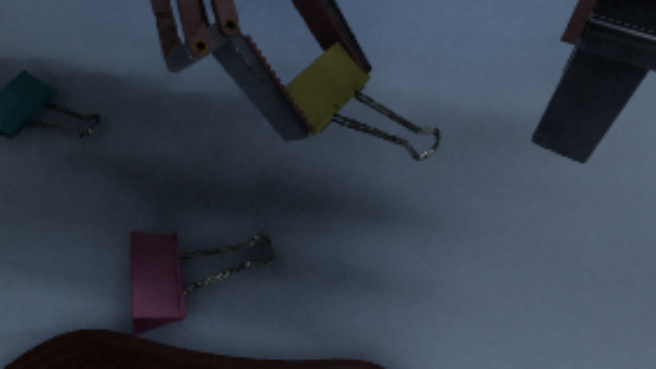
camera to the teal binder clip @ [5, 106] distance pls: about 326 millimetres
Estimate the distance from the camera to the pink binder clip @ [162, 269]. about 263 millimetres
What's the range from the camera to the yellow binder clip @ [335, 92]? about 240 millimetres
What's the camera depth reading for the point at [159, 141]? about 329 millimetres
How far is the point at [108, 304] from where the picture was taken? about 262 millimetres
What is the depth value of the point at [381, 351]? about 253 millimetres
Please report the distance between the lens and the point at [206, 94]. about 358 millimetres
